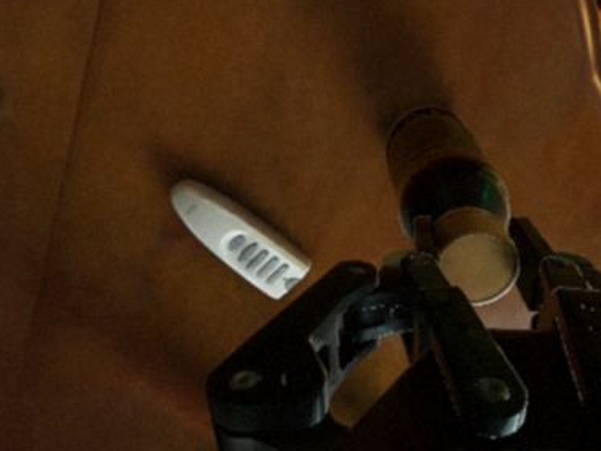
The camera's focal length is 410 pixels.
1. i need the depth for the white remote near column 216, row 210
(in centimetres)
~36.8 cm
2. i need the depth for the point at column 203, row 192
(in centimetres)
~37.3 cm
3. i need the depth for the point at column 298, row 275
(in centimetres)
~38.7 cm
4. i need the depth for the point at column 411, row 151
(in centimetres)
~22.2 cm
